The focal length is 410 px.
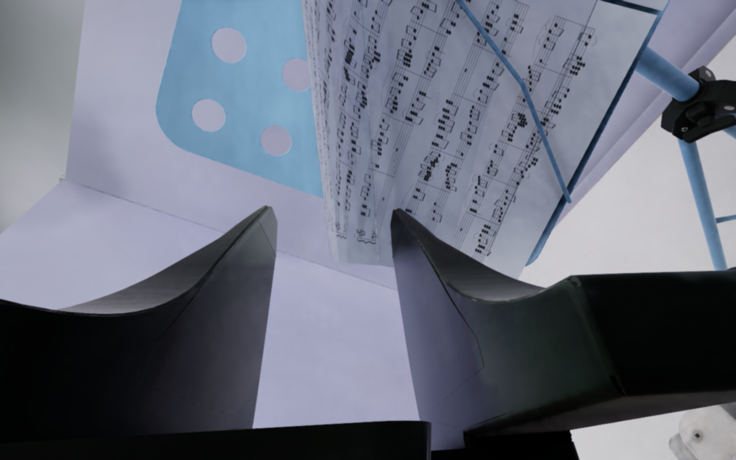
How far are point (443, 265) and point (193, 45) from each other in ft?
0.716

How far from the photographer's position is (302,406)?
0.622m

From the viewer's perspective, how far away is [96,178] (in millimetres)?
759

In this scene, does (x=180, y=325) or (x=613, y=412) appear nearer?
(x=613, y=412)

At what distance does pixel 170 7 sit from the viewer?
60.8 cm

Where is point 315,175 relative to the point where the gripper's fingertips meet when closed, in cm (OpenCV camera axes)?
(-2.1, -2.7, 12.7)

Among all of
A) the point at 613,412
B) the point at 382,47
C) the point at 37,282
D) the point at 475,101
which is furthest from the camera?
the point at 37,282

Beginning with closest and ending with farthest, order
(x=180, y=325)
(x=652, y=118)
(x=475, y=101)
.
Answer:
1. (x=180, y=325)
2. (x=475, y=101)
3. (x=652, y=118)

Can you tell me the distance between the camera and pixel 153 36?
0.629 meters

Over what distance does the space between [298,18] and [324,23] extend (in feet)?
0.160

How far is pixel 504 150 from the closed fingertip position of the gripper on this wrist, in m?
0.181

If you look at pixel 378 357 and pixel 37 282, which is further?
pixel 378 357

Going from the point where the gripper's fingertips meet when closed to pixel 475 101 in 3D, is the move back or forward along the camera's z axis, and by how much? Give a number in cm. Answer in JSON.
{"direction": "forward", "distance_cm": 12.9}

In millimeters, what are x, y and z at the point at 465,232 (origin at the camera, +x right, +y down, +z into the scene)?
(72, 2, 300)

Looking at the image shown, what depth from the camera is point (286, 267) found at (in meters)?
0.852

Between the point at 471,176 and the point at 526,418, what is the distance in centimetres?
25.3

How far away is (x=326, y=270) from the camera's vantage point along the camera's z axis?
907mm

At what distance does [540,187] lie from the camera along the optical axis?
28.1 cm

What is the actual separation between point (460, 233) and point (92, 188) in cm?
75.9

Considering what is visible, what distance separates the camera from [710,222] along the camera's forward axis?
440 millimetres

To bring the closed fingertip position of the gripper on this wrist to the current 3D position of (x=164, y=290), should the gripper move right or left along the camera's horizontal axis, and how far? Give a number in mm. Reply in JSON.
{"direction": "left", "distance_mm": 26}

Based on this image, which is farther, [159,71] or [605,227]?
[605,227]

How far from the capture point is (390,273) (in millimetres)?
951

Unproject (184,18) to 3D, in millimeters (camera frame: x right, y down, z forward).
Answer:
(-104, -120, 230)

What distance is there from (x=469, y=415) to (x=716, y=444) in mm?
282

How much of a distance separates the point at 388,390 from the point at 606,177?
577 millimetres

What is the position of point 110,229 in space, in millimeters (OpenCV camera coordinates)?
(-452, -2, 712)
